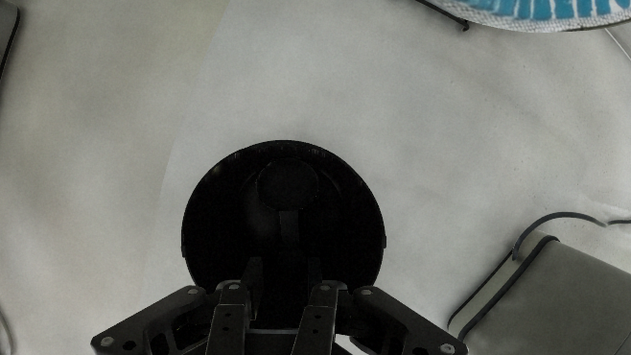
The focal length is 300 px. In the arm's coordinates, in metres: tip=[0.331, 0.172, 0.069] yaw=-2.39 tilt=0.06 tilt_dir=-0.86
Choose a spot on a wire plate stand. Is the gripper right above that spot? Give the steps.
Wire plate stand: pixel (457, 19)
Going straight down, the gripper lands at: (292, 233)
Gap right in the image ≈ 0.169 m
Gap up in the image ≈ 0.221 m
Image right, in the arm's axes = (cos(yaw), sin(yaw)) = (cos(-2.39), sin(-2.39)) = (-0.731, -0.683)
Image up, in the arm's axes = (-sin(yaw), cos(yaw)) = (0.683, -0.731)
Move = gap right × image right + gap up × image up = 0.169 × (-0.731, -0.683) + 0.221 × (0.683, -0.731) = (0.027, -0.277) m
Goal = tip + move = (0.331, 0.172) + (0.027, -0.277) = (0.358, -0.105) m
Distance to move = √(0.027² + (-0.277)²) = 0.278 m
Lined up (within 0.02 m)? 0.278 ≥ 0.02, so no
